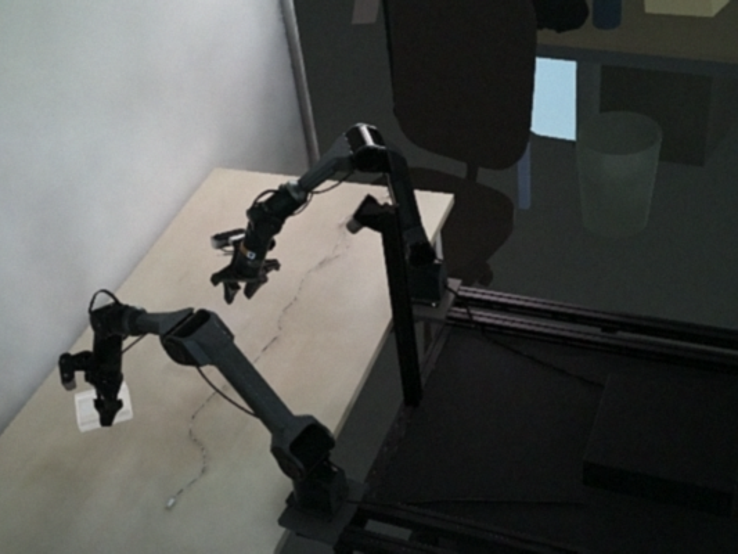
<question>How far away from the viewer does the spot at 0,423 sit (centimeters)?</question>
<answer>220</answer>
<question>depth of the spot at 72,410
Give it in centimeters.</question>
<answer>224</answer>
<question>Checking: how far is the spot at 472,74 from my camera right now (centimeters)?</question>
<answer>296</answer>
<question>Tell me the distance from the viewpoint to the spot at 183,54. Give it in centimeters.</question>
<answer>268</answer>
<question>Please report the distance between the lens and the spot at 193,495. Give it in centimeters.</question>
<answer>202</answer>
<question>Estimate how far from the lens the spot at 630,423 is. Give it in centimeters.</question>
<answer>196</answer>
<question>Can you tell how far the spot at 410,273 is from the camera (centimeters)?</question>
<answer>229</answer>
